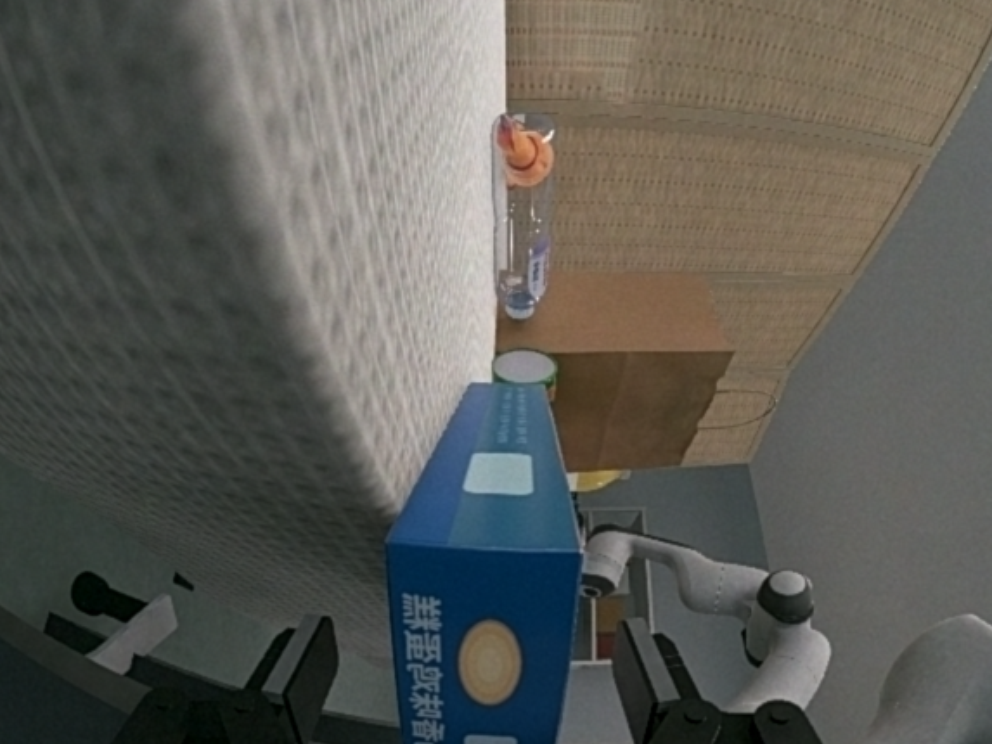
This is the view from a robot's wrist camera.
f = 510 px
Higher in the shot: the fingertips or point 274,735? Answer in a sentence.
In the shot, the fingertips appear higher than point 274,735.

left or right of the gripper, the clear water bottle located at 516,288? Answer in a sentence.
With the gripper as reference, the clear water bottle located at 516,288 sits to the right.

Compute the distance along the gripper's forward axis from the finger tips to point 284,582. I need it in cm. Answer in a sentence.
Looking down the gripper's axis, the fingertips are behind point 284,582 by 6.1 centimeters.

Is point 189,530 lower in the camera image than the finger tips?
No.

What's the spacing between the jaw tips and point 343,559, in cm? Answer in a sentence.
Measured at the fingertips, my distance to point 343,559 is 4.9 centimeters.

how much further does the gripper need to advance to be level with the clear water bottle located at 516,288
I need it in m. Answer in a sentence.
Measured along the approach axis, the fingertips are short of the clear water bottle located at 516,288 by 0.391 meters.

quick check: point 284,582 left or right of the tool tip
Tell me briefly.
Point 284,582 lies to the gripper's left.

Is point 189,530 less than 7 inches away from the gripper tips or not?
Yes

